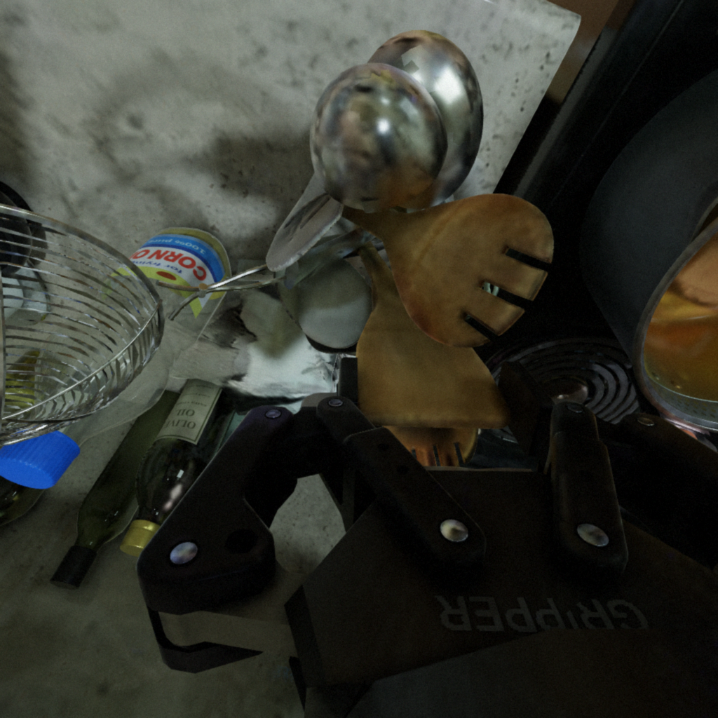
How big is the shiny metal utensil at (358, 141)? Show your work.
Real span ≈ 5.5 cm
Edges: (311, 158), (440, 113)
Span in pixels = sqrt((440 - 311)^2 + (158 - 113)^2) = 137 px
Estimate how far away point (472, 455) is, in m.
0.23
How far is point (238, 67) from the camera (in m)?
0.32
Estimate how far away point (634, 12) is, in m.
0.24
